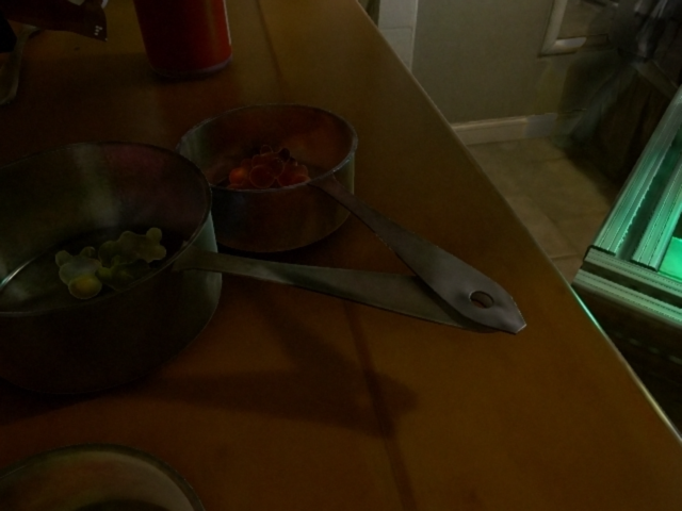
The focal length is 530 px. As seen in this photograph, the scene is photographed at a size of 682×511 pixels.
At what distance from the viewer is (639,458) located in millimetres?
145

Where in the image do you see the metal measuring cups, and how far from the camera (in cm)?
[305,214], 19.4 cm

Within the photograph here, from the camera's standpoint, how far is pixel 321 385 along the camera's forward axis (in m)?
0.163

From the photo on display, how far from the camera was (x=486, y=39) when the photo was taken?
1715 millimetres

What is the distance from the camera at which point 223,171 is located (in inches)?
9.54

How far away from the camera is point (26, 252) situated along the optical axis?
19.9 cm

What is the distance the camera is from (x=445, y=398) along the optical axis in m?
0.159

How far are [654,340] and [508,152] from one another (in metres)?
1.763

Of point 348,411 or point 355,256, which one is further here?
point 355,256

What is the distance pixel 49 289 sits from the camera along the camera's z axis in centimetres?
19.1

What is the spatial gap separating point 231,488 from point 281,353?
0.045m

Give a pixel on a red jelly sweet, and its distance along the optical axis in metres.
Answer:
(263,166), 0.216 metres

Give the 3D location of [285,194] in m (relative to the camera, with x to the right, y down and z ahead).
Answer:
(-0.020, -0.022, 0.185)

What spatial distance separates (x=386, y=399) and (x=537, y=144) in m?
2.003

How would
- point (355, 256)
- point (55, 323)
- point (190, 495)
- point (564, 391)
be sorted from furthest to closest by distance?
point (355, 256)
point (564, 391)
point (55, 323)
point (190, 495)

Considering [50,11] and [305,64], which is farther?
[305,64]

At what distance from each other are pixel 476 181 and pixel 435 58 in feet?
5.300

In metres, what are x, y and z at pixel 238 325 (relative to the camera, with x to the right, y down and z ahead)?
(-0.035, 0.024, 0.181)

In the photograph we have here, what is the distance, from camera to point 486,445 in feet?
0.486
